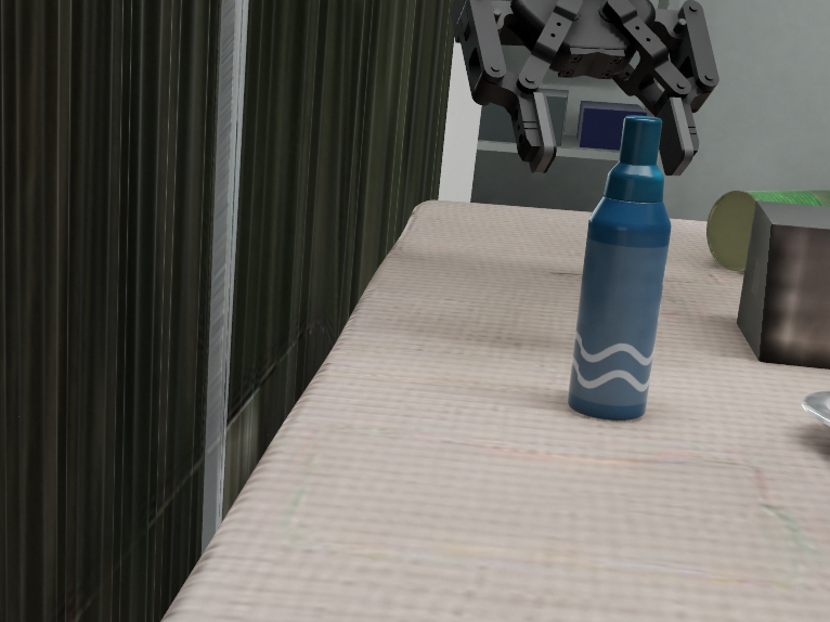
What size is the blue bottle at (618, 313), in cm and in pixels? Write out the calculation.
Physical size ≈ 10.9 cm
Opposite edges: (605, 419), (632, 201)
Size in the image = √((632 − 605)² + (419 − 201)²) = 220 px
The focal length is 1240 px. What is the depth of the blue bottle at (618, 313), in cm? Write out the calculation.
Distance from the camera = focal length × physical size ÷ size in the image = 1240 × 10.9 ÷ 220 = 61.4 cm
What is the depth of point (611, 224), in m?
0.60
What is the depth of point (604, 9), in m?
0.68
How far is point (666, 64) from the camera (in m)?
0.67
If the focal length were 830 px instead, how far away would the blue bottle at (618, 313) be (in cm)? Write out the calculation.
Distance from the camera = focal length × physical size ÷ size in the image = 830 × 10.9 ÷ 220 = 41.1 cm
